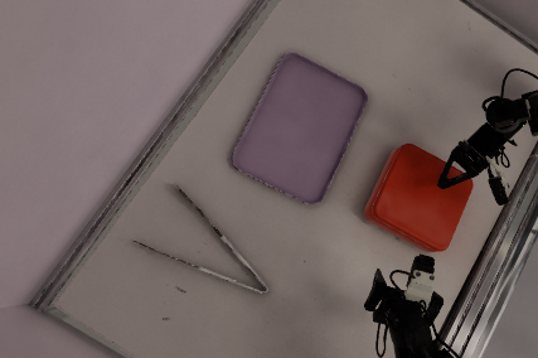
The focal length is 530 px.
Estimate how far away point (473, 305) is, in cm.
115.6
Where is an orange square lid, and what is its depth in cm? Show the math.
Location: (406, 182)
Edges: (384, 177), (461, 216)
Apparent span = sqrt((461 - 384)^2 + (216 - 177)^2) = 86 px
Real span: about 18.6 cm
Distance from the camera = focal length * real span / apparent span = 530 * 18.6 / 86 = 114.6 cm
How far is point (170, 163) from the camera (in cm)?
111.6
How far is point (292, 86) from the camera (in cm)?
119.7
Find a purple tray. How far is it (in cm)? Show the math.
Location: (306, 97)
Edges: (272, 187), (330, 70)
Apparent span = sqrt((330 - 272)^2 + (187 - 70)^2) = 131 px
Real span: about 30.5 cm
Distance from the camera = focal length * real span / apparent span = 530 * 30.5 / 131 = 123.4 cm
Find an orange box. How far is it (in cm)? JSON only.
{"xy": [368, 214], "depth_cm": 114.1}
